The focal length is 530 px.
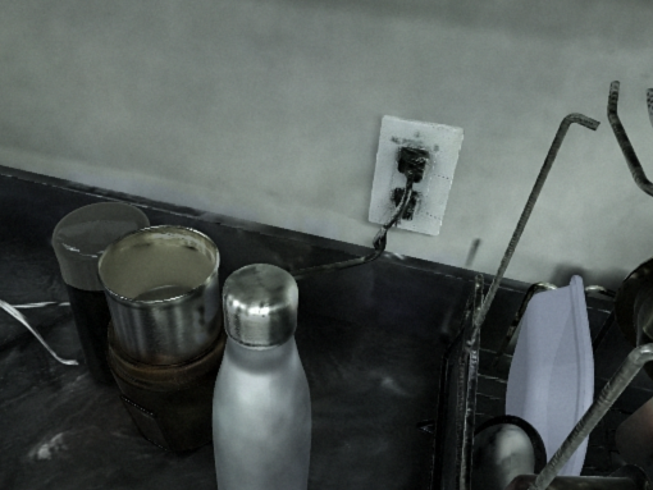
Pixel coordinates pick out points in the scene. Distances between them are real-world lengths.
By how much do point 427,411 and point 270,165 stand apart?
299mm

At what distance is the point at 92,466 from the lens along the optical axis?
46.0 cm

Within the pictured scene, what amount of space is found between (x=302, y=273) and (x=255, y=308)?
0.927ft

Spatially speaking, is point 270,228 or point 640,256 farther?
point 270,228

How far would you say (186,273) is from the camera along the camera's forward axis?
1.477ft

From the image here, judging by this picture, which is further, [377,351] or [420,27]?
[377,351]

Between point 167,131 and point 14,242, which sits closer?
point 167,131

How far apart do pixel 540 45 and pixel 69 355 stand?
0.54 meters

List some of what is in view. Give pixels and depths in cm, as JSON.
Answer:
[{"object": "black plug", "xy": [415, 172], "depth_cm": 46.7}, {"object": "black dish rack", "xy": [484, 384], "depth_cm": 54.1}, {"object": "silver bottle", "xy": [257, 430], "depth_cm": 31.4}]

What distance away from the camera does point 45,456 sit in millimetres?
464

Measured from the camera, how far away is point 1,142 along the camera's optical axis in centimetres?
63.1

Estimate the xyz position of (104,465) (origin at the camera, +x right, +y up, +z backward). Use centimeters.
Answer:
(-20.0, -19.8, -46.2)

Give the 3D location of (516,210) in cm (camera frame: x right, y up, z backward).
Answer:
(17.9, 3.2, -50.6)

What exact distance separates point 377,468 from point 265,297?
285 millimetres

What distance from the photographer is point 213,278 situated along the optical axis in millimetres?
386

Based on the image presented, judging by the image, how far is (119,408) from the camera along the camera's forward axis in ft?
1.67

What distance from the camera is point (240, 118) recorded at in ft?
1.73

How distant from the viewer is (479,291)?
433mm
